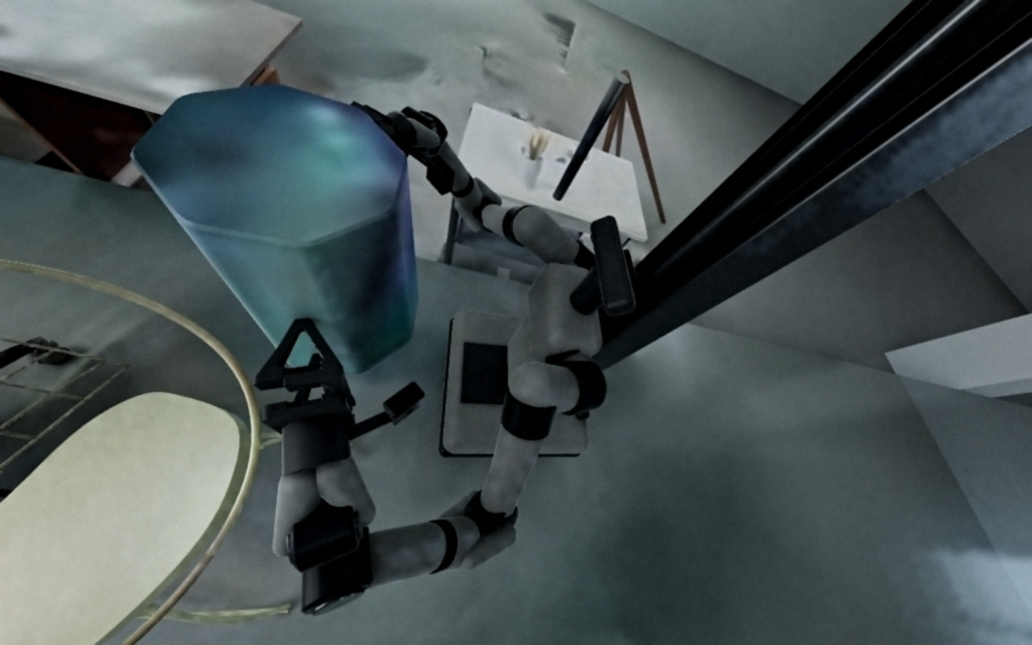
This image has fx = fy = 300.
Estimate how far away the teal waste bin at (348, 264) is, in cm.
26.7
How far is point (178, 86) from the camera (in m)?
0.918
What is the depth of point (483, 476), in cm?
103.3
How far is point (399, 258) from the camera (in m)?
0.331
